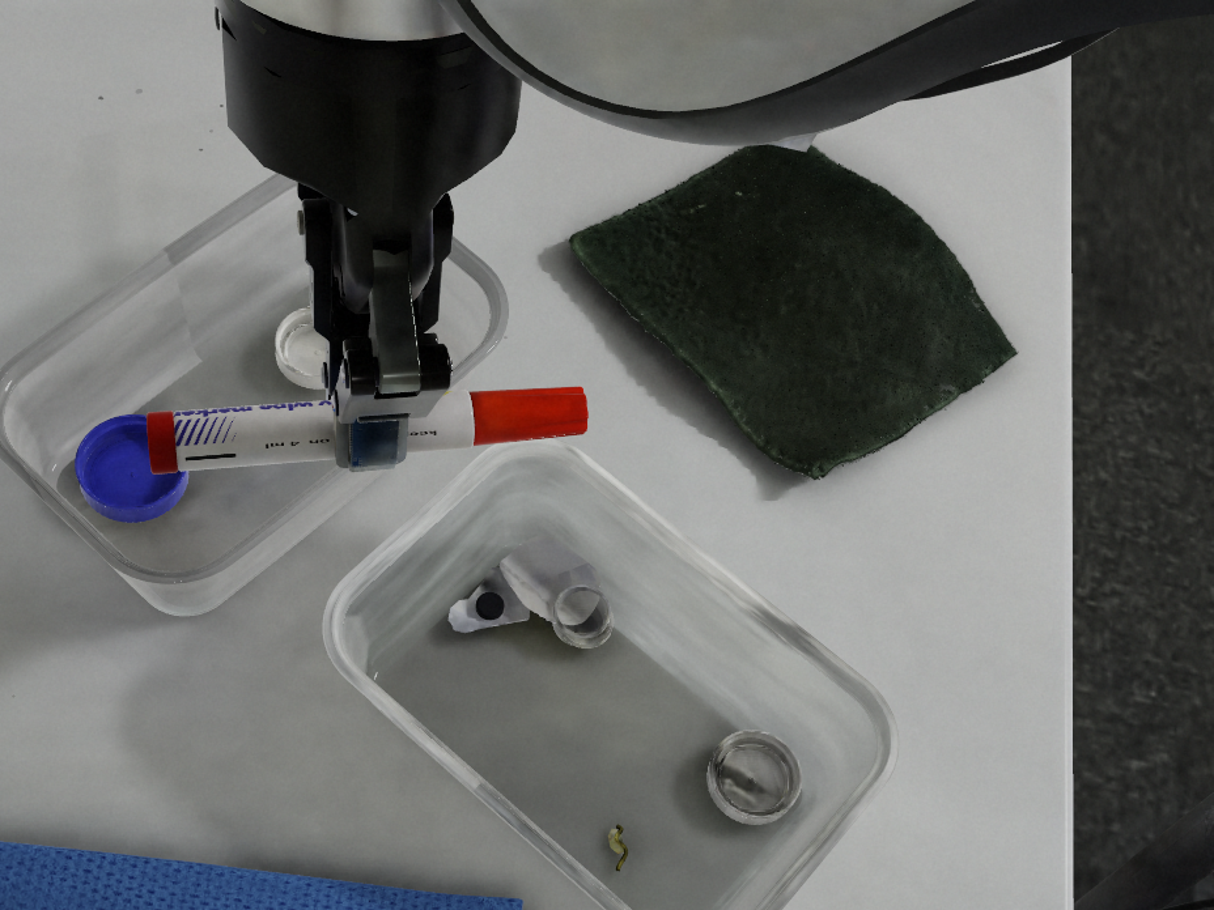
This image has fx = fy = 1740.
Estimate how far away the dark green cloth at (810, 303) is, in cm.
73.7
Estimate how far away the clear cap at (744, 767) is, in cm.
58.0
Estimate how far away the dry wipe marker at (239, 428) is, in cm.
52.2
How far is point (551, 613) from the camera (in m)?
0.613
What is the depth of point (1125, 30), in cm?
210.0
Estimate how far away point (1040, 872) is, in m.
0.597
